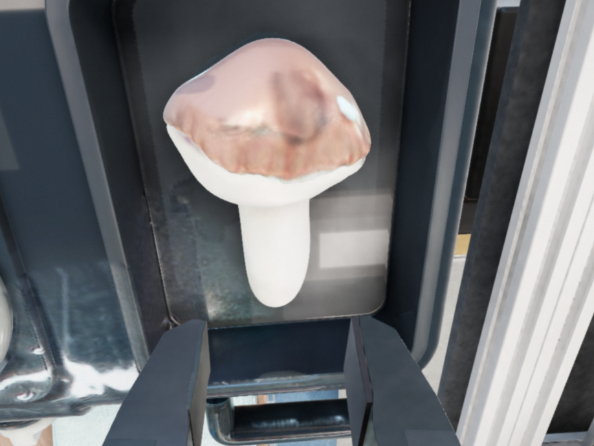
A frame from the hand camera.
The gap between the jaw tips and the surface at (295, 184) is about 4.8 cm.
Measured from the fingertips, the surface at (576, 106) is 13.8 cm away.
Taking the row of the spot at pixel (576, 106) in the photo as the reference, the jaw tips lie below it.
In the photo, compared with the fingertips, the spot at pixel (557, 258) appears higher.
